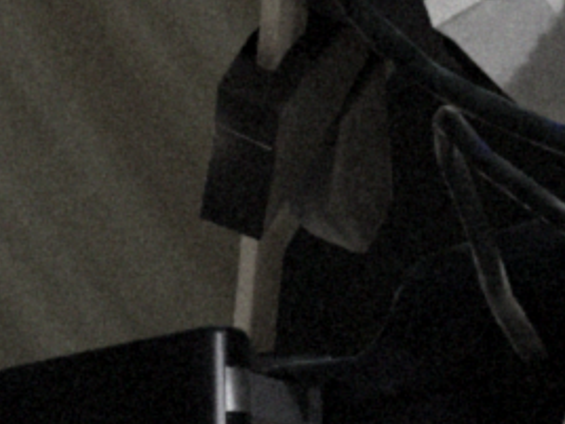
1. Find out if point (418, 275) is farther than 0.3 metres from the camera
yes
2. Find out if point (125, 182) is farther than 4 metres from the camera
no
3. Find out if point (11, 100) is farther than 1 metre from the camera
yes
4. Find out if point (114, 148) is farther than 5 metres from the camera
no
5. Find out if point (511, 395) is farther than 1 metre from the camera
no
